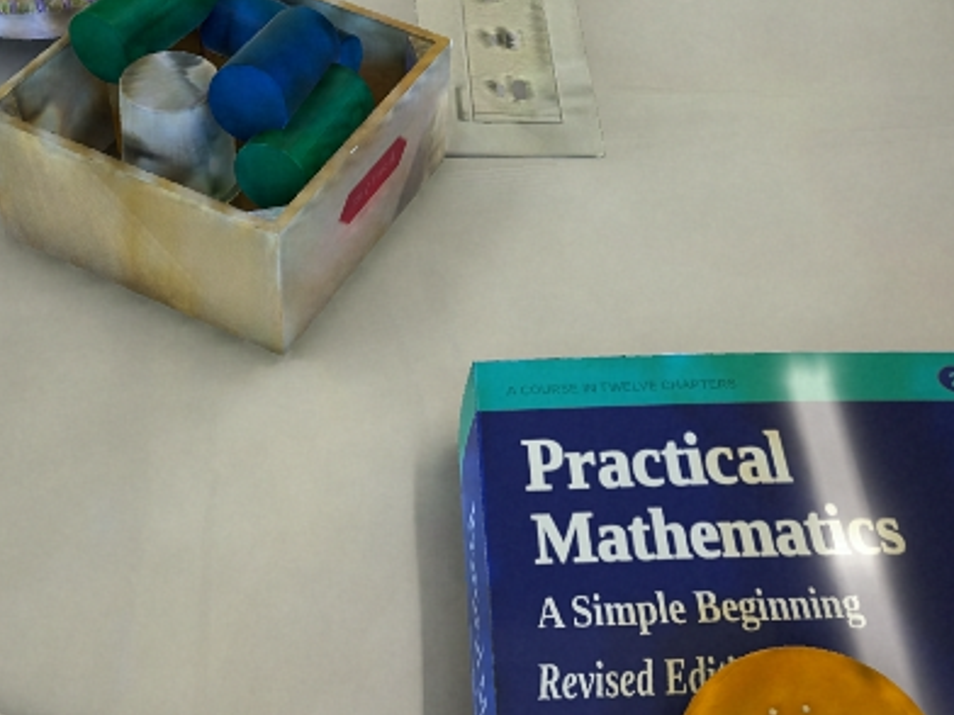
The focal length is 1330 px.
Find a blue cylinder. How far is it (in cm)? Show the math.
Pixel: (244, 93)
Edges: (246, 45), (302, 101)
Apparent size = sqrt((302 - 246)^2 + (101 - 45)^2) = 79 px
Real size: about 2.8 cm
Distance from the camera = focal length * real size / apparent size = 1330 * 2.8 / 79 = 47.1 cm
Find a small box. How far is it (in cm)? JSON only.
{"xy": [142, 251], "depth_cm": 49.2}
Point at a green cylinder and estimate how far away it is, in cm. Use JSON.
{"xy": [156, 25], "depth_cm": 50.6}
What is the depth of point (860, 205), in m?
0.57
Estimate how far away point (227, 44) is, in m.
0.54
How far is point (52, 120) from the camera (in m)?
0.52
